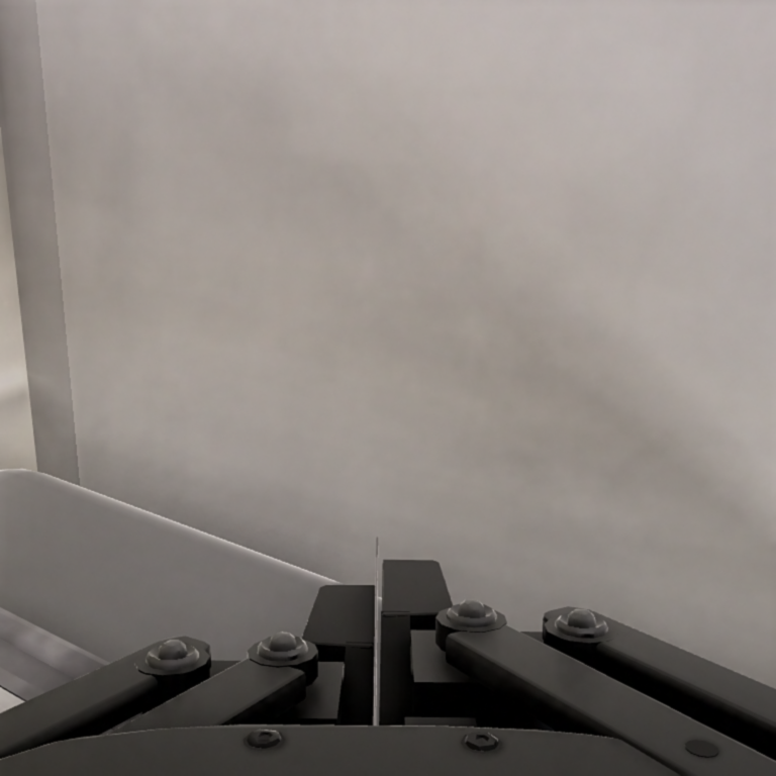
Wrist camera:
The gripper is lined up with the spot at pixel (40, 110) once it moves 89 mm to the left and 92 mm up.
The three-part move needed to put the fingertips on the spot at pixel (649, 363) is 48 mm to the right, 32 mm up and 39 mm forward.
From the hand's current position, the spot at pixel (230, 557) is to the left.
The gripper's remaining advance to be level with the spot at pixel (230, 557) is 65 mm.
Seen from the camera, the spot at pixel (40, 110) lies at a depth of 220 mm.
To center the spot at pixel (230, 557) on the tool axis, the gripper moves 32 mm to the left and 11 mm down.
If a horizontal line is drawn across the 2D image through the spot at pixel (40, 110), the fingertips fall below it.
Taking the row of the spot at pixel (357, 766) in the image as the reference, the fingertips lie above it.
